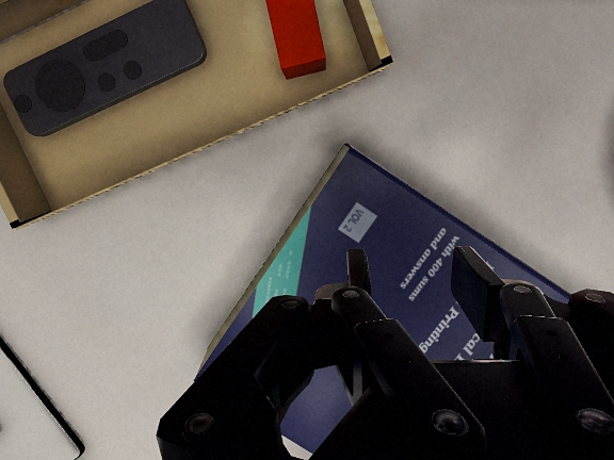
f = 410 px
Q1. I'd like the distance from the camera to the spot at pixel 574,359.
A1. 8.7 cm or so.

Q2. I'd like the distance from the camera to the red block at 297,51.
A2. 24.4 cm or so.

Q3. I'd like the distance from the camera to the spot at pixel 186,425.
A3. 8.0 cm or so.

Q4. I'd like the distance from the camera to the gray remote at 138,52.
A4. 27.1 cm or so.

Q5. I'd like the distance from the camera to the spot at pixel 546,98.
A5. 27.4 cm or so.

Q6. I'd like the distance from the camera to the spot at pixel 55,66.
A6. 27.5 cm or so.

